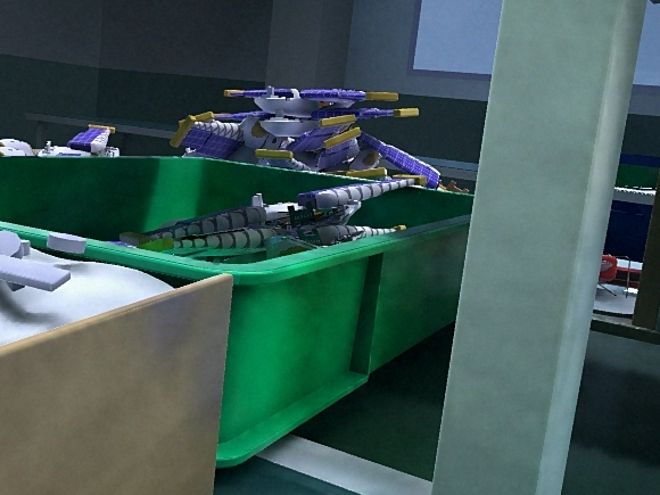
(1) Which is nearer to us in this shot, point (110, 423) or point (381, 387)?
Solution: Point (110, 423).
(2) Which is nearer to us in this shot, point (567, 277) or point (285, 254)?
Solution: Point (567, 277).
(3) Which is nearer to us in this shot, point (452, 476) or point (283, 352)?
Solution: Point (452, 476).
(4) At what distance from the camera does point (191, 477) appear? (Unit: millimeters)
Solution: Around 260 mm.
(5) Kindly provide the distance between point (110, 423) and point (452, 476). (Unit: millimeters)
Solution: Around 141 mm.
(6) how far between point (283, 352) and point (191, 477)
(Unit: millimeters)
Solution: Around 104 mm.
